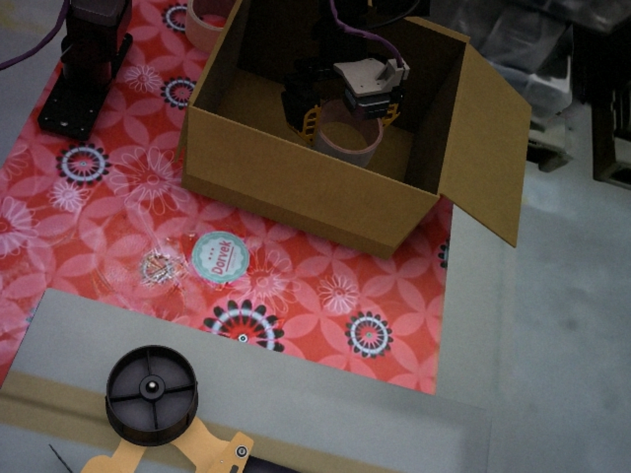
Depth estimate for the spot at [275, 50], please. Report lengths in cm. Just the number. 100.5
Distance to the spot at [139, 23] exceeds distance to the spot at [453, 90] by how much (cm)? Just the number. 15.0
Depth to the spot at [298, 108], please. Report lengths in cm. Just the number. 78.6
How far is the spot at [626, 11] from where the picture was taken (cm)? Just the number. 164.4
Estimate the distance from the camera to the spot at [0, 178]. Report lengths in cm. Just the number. 87.3
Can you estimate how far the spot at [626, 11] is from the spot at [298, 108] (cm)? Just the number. 121.5
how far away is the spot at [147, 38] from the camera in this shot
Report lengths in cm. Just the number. 104.0
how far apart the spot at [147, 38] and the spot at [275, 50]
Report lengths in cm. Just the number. 20.1
